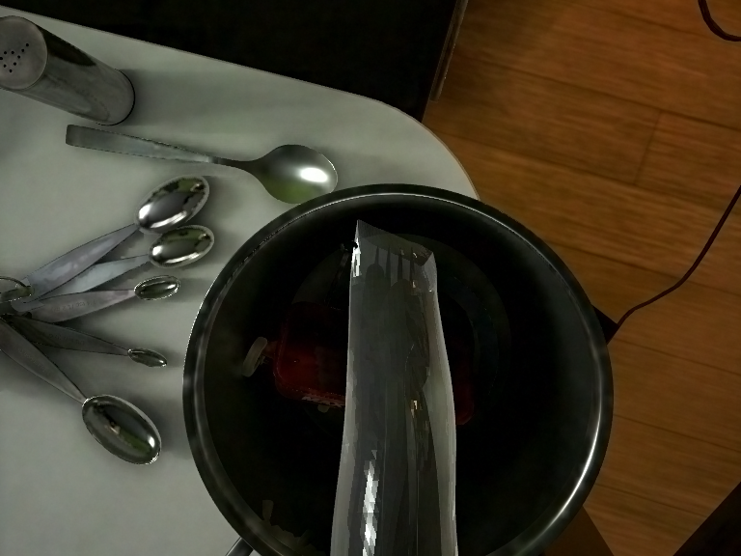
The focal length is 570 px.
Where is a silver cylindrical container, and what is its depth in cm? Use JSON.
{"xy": [47, 71], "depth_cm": 24.9}
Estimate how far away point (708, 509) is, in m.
1.045
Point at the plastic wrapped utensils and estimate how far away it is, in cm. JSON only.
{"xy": [382, 433], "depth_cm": 22.5}
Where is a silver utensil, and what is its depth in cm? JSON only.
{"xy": [312, 174], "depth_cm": 31.6}
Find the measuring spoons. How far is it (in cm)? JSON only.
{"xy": [114, 424], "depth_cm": 34.0}
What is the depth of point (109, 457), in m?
0.345
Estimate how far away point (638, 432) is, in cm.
104.0
